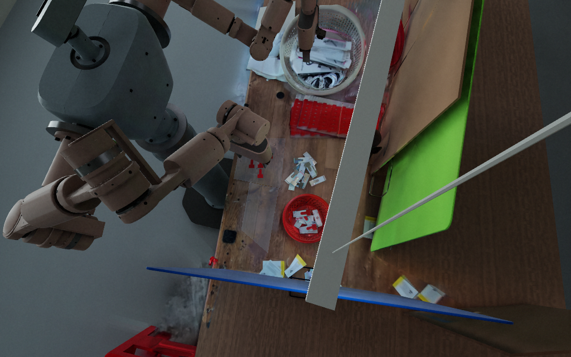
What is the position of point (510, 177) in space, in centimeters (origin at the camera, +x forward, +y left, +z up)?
(115.0, -84.8, 0.3)

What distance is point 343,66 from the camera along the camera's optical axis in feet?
4.000

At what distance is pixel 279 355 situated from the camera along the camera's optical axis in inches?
39.60

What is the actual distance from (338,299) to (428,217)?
1.817 ft

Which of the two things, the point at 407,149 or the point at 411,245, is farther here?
the point at 411,245

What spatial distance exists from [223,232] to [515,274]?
40.68 inches

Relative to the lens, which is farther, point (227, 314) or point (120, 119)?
point (227, 314)

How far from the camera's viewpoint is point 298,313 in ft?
3.414

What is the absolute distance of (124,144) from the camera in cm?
47.6

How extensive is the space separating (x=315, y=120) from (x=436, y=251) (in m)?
0.664

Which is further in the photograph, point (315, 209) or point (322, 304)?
point (315, 209)

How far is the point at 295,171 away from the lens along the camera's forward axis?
3.878ft

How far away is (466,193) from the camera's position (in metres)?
1.139

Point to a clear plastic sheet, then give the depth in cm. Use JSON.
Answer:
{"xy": [262, 206], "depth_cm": 115.2}

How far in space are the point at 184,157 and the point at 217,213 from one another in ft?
4.462

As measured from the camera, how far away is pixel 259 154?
0.794 meters

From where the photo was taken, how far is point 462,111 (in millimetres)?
597

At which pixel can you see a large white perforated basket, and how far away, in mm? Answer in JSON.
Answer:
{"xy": [293, 24], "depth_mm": 1211}

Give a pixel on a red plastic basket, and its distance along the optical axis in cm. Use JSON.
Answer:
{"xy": [301, 239], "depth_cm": 106.2}

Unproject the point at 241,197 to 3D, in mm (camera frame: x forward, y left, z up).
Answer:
(1169, 168, -72)
